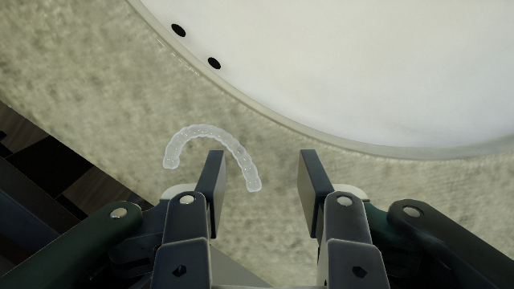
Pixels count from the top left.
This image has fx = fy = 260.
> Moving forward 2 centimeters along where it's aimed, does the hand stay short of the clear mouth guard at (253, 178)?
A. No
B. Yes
B.
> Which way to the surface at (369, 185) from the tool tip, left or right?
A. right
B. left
A.
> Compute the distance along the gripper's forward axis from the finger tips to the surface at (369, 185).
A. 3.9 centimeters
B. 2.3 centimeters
A.
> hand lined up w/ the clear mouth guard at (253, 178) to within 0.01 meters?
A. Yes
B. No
B.
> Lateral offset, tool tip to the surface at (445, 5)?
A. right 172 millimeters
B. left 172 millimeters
A.
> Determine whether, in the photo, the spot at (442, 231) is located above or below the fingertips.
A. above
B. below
B.
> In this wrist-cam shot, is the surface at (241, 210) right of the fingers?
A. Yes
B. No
B.
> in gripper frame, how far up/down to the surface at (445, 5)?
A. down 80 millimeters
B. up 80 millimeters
B.
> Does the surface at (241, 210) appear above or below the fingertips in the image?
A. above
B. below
B.
